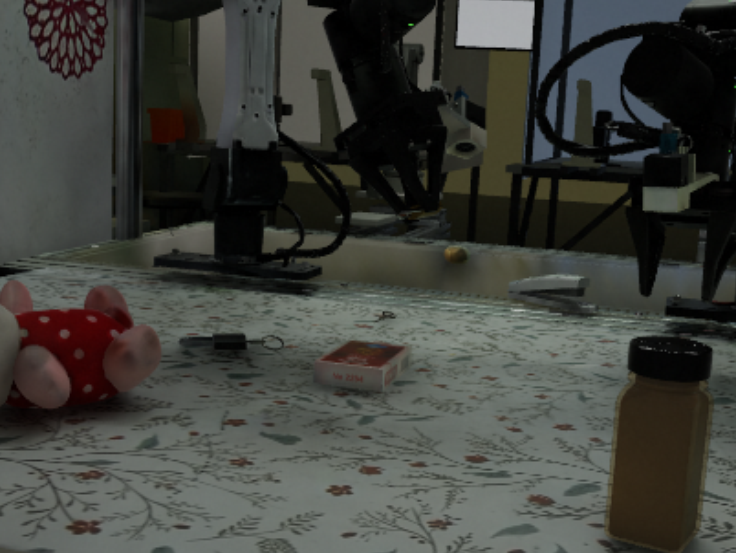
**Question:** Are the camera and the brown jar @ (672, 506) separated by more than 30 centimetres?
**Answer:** yes

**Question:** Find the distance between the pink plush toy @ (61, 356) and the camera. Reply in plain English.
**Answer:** Its depth is about 72.0 centimetres.

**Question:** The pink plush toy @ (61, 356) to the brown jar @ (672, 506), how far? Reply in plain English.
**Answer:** Just about 42.2 centimetres.

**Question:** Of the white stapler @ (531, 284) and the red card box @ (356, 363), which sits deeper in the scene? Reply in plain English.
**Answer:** The white stapler sits farther back.

